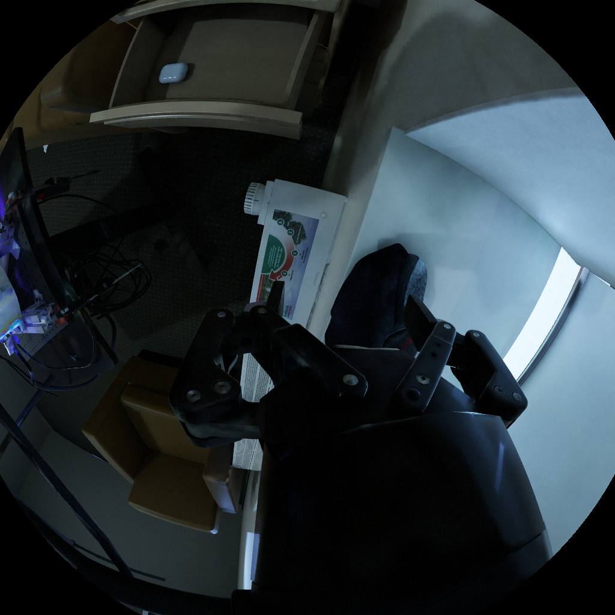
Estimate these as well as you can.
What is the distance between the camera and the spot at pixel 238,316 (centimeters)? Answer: Maybe 11.6 centimeters.
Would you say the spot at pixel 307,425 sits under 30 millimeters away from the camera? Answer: Nope
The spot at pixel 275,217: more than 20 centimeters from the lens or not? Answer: Yep
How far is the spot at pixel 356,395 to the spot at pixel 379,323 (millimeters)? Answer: About 175 millimeters.
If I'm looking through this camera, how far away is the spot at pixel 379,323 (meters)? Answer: Around 0.234 meters.
